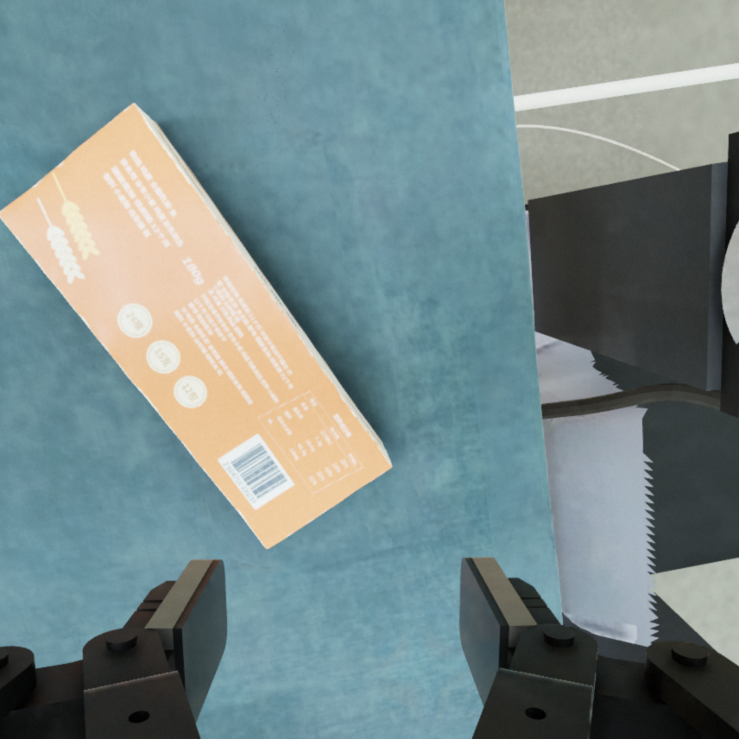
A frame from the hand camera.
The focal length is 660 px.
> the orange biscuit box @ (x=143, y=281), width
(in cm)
I'd say 9.0 cm.
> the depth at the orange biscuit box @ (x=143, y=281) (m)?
Roughly 0.335 m from the viewpoint.
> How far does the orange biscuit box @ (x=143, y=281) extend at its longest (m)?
0.223 m or so.
